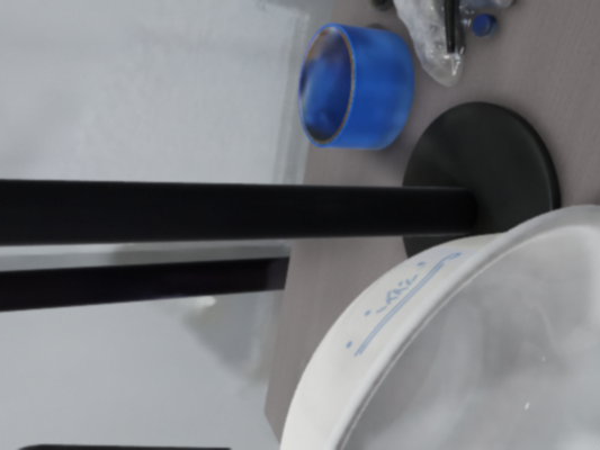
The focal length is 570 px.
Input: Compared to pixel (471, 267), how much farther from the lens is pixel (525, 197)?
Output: About 15.2 cm
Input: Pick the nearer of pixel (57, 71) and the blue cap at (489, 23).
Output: The blue cap at (489, 23)
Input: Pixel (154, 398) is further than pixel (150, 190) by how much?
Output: About 49.3 cm
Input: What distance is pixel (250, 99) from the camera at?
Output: About 61.0 cm
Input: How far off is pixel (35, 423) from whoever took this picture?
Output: About 66.9 cm
